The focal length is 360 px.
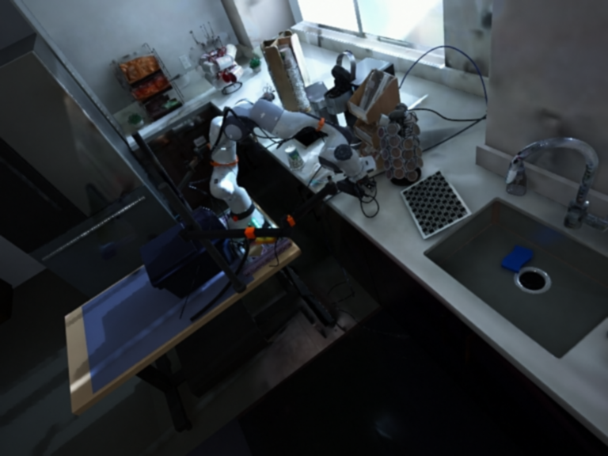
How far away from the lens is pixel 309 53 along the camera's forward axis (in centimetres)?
305.9

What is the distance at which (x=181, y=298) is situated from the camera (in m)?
1.754

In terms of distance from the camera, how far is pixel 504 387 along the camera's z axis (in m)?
1.266

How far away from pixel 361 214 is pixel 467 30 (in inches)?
43.06

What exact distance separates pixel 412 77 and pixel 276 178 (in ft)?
3.699

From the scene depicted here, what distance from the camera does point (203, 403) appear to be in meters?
2.188

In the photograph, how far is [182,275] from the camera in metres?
1.658

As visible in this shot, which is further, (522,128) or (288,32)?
(288,32)

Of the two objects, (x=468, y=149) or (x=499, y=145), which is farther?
(x=468, y=149)

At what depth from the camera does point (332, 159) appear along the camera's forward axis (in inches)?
55.47

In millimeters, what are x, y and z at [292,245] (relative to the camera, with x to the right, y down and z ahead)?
(-58, 85, 1783)

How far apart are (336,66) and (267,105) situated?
23.92 inches

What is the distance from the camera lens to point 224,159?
1.537 metres

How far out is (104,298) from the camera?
1.926 metres

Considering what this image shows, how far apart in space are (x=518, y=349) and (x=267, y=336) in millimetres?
1612

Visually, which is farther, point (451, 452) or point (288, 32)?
point (288, 32)

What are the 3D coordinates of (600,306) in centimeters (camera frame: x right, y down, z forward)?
(101.3, 26.9, 121.6)
